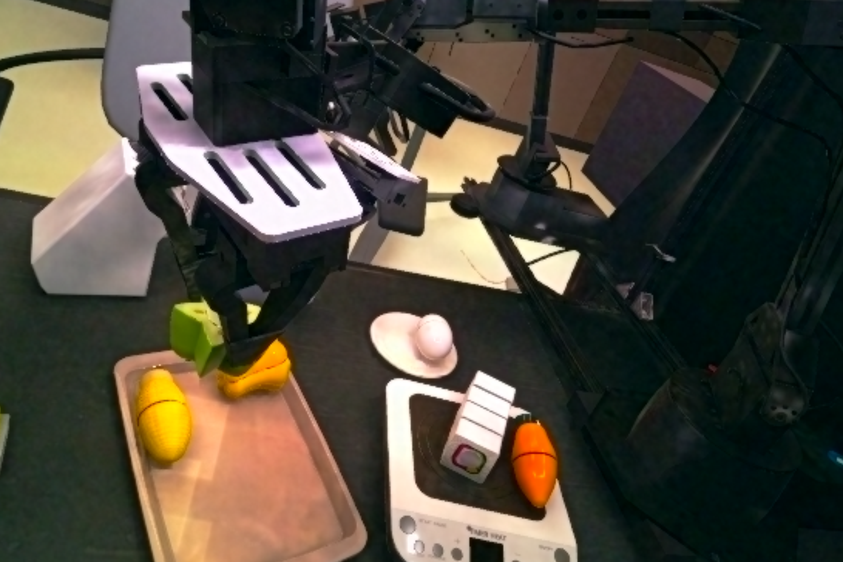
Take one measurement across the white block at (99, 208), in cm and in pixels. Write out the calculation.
Physical size ~ 12.6 cm
Endpoints: (96, 294), (101, 157)
Size in the image = sqrt((101 - 96)**2 + (294 - 157)**2) = 137 px
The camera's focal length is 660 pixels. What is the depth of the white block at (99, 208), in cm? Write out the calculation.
Distance = focal length * physical size / size in the image = 660 * 12.6 / 137 = 60.7 cm
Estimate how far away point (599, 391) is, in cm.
73.5
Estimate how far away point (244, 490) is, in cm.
49.0
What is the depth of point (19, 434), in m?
0.47
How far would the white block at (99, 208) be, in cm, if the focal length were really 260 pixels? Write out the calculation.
Distance = focal length * physical size / size in the image = 260 * 12.6 / 137 = 23.9 cm
